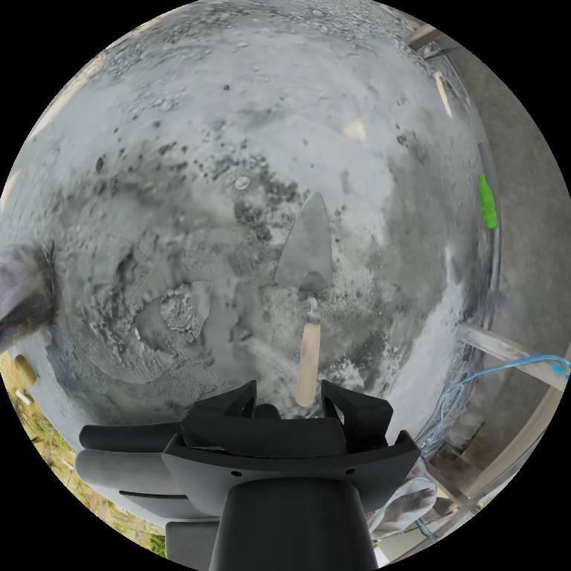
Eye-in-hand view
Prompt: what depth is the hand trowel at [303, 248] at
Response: about 0.351 metres

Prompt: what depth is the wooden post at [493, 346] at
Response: about 0.429 metres

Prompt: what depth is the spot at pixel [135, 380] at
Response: about 0.309 metres

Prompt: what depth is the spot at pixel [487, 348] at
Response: about 0.455 metres

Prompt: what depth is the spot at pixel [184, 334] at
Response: about 0.322 metres

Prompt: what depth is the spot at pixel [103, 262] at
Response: about 0.250 metres

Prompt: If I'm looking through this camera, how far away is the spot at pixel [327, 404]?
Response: about 0.134 metres

